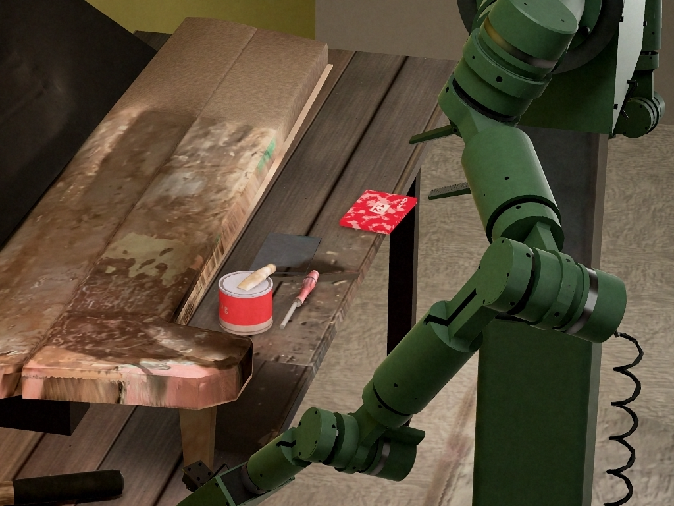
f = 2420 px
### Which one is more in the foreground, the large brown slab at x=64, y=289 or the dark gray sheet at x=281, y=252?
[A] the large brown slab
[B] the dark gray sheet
A

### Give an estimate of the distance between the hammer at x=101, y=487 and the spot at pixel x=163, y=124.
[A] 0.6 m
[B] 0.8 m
B

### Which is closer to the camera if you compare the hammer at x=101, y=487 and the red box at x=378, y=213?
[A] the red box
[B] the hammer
B

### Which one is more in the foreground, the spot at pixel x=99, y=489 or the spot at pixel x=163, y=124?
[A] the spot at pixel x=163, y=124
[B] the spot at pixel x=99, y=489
B

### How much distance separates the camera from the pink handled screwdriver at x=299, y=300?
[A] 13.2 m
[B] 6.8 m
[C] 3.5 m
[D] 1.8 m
C

